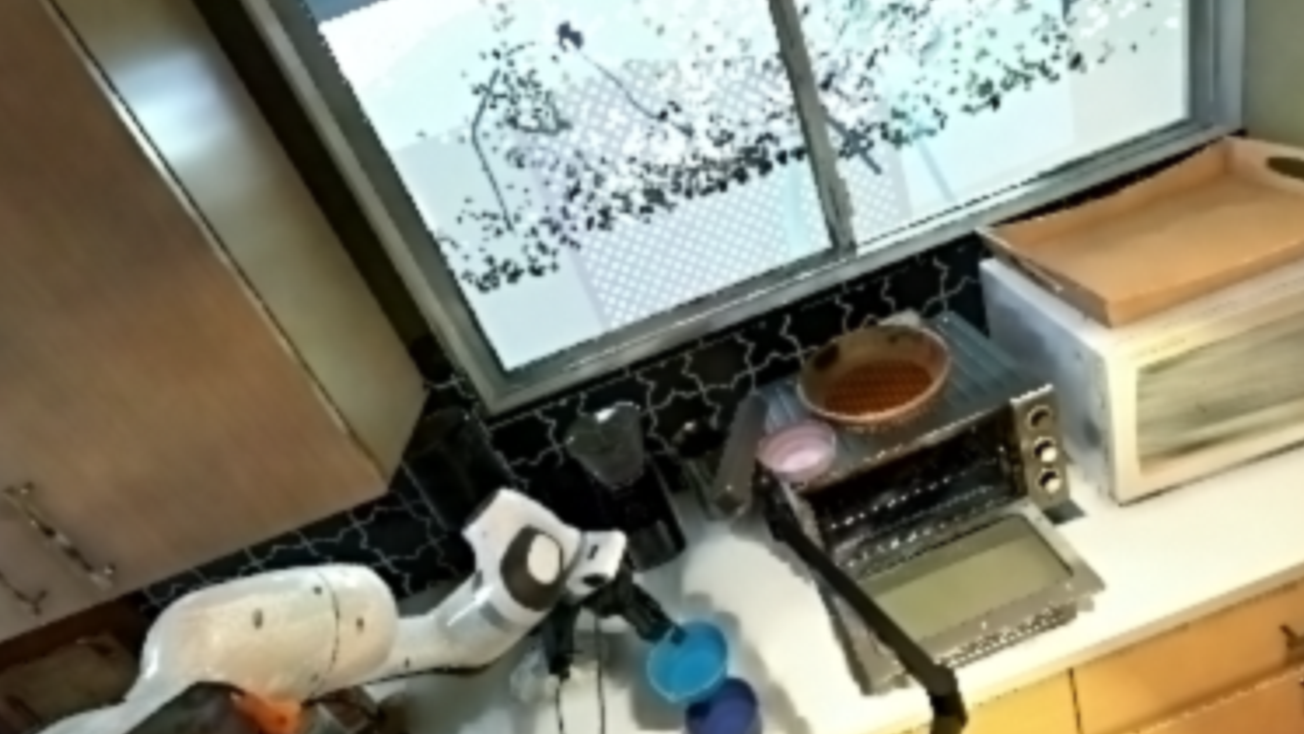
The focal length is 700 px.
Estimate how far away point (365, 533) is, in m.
1.425
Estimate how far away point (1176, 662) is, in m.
1.015
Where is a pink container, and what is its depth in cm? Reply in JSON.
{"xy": [809, 459], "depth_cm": 105.8}
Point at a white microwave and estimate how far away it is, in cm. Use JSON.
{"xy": [1158, 389], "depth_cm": 100.1}
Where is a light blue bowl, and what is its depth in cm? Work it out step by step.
Position in the image: (700, 679)
Edges: (660, 692), (723, 629)
Apparent size = √((723 − 660)² + (692 − 629)²) = 89 px
Physical size ≈ 11.9 cm
Distance = focal length × physical size / apparent size = 700 × 11.9 / 89 = 93.6 cm
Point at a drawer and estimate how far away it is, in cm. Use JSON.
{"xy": [1179, 665], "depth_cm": 102.0}
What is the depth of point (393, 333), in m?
1.255
